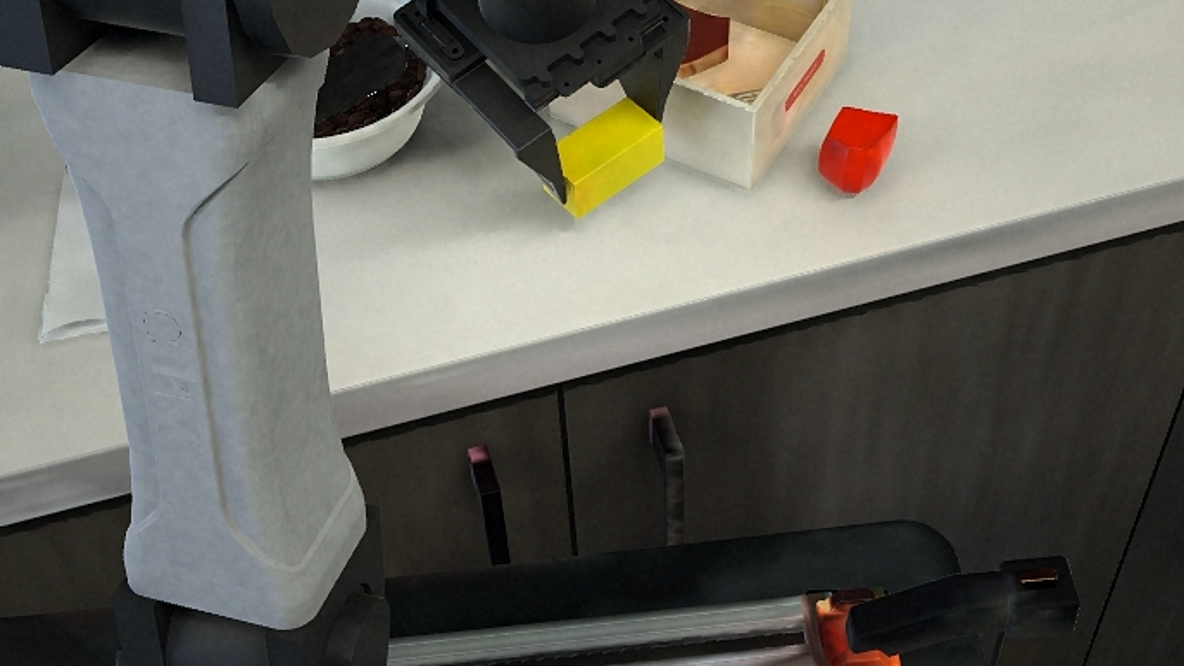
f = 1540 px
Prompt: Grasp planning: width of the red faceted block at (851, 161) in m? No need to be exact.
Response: 0.04

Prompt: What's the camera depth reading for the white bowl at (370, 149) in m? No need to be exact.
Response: 0.85

